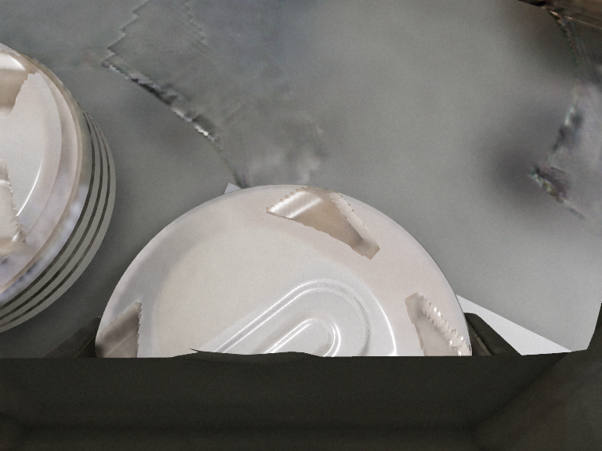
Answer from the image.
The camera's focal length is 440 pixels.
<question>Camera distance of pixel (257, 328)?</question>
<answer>8.3 cm.</answer>
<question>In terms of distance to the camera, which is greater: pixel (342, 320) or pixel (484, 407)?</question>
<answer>It's pixel (342, 320).</answer>
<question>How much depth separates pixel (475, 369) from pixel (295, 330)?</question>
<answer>Pixel (295, 330) sits 6.4 cm further back.</answer>
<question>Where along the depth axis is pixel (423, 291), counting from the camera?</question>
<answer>Approximately 8.9 cm.</answer>
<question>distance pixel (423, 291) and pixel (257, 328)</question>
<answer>My estimate is 3.4 cm.</answer>
